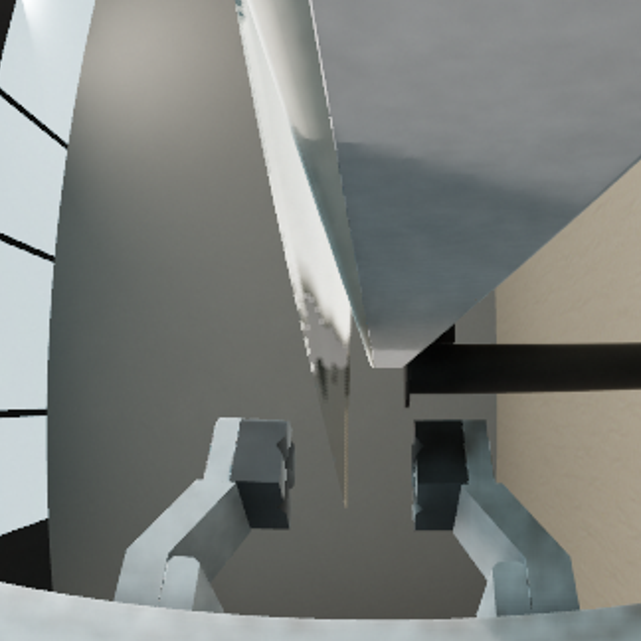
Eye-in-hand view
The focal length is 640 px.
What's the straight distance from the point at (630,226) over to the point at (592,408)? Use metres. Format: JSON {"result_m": 0.62}
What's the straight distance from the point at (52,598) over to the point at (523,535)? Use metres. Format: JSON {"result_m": 0.08}
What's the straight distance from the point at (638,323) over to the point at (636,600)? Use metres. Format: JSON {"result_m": 0.74}
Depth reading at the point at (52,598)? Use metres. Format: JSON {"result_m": 0.09}
